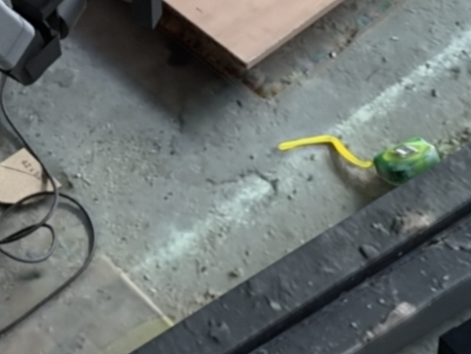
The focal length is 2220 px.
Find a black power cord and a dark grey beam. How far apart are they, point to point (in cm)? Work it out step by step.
Black power cord: pixel (33, 227), depth ≈ 254.0 cm
Dark grey beam: pixel (359, 322), depth ≈ 235.2 cm
Gap in the image plane ≈ 36.1 cm
Depth gap = 254.0 - 235.2 = 18.8 cm
Distance = sqrt(gap in the image plane^2 + depth gap^2) = sqrt(36.1^2 + 18.8^2) = 40.7 cm
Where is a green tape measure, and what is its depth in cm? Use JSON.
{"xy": [397, 158], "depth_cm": 255.6}
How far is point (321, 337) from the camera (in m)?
2.35
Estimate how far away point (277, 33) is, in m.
2.69
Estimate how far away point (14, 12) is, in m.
2.40
